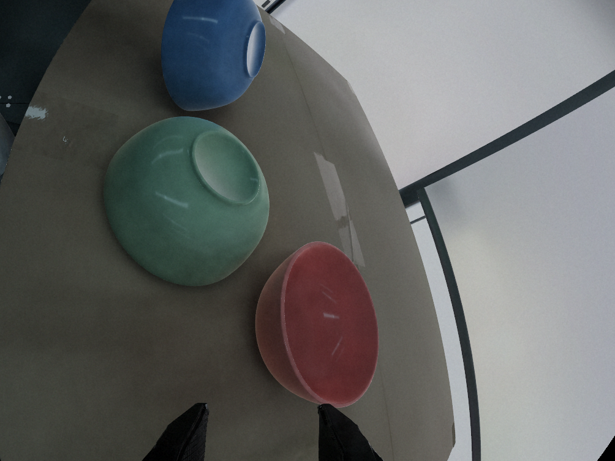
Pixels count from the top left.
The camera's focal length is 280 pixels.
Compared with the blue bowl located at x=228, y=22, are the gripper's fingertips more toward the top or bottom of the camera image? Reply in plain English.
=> The gripper's fingertips are closer to the bottom edge than the blue bowl located at x=228, y=22.
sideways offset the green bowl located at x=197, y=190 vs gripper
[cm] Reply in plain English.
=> Seen from the wrist camera, the green bowl located at x=197, y=190 is offset from the fingertips by 3.8 centimeters left.
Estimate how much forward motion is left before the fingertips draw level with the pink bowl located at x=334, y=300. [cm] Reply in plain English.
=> The fingertips would come level with the pink bowl located at x=334, y=300 after a forward move of 17.4 centimeters.
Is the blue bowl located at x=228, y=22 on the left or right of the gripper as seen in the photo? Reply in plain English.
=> Compared with the jaws, the blue bowl located at x=228, y=22 is off to the left.
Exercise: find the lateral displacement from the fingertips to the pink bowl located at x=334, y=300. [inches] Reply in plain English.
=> The arm's lateral step to align the jaws with the pink bowl located at x=334, y=300 is 2.7 inches right.
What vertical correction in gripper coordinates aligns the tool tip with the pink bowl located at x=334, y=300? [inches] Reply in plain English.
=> In the gripper's frame, the vertical correction needed to align with the pink bowl located at x=334, y=300 is 2.2 inches down.
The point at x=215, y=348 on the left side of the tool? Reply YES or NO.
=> YES.
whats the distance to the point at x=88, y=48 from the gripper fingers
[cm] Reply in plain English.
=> The straight-line distance between the gripper tips and the point at x=88, y=48 is 30.0 centimeters.
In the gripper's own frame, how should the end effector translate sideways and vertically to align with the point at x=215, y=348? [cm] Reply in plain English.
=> To center the point at x=215, y=348 on the tool axis, the gripper moves 3.4 centimeters left and 4.7 centimeters down.
